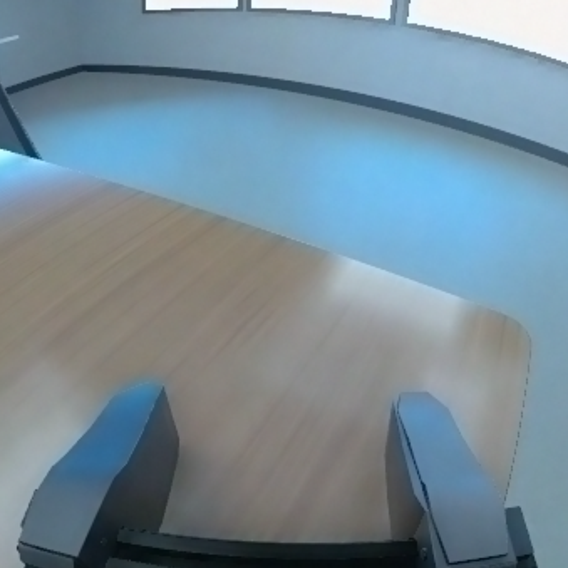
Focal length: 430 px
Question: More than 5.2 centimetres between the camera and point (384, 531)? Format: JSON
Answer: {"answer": true}

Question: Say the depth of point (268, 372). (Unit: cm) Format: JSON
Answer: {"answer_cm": 13.1}

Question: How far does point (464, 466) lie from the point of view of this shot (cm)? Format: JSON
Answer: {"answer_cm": 6.9}

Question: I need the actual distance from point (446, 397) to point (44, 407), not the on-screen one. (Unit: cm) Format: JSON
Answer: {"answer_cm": 12.6}

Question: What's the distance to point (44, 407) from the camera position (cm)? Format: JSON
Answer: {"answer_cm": 11.5}

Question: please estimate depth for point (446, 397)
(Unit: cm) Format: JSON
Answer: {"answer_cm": 12.4}

